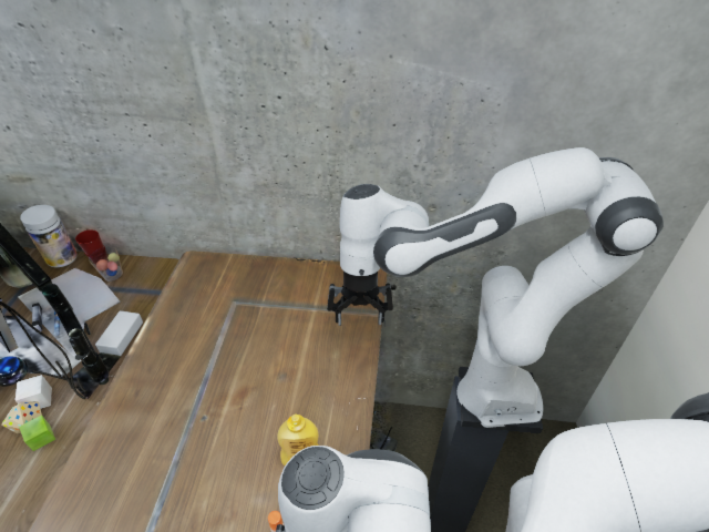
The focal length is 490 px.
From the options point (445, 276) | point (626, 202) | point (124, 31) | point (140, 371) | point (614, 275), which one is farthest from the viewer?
point (445, 276)

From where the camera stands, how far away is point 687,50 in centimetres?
116.1

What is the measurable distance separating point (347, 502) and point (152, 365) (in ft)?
3.46

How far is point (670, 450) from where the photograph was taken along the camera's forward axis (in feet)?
1.52

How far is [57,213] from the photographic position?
176.1cm

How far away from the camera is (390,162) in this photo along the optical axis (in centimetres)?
145.9

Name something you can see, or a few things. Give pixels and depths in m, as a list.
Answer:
- cylindrical container (50, 231): 1.699 m
- green cube block (32, 436): 1.264 m
- white cube block (33, 386): 1.357 m
- red cup (90, 245): 1.713 m
- white box (109, 343): 1.492 m

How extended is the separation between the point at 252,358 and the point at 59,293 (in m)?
0.61

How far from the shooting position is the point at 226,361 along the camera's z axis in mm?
1434

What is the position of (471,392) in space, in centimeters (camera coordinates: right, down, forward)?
(30.1, 32.6, 126.8)

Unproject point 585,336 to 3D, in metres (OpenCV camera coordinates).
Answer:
(0.872, 0.265, 1.859)

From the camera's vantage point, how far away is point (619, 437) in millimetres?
490

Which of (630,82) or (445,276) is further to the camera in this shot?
(445,276)

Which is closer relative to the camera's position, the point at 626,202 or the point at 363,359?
the point at 626,202

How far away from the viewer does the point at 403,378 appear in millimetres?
2182

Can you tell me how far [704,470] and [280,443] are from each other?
869mm

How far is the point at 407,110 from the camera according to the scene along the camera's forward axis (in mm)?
1344

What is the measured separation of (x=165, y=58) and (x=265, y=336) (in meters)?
0.83
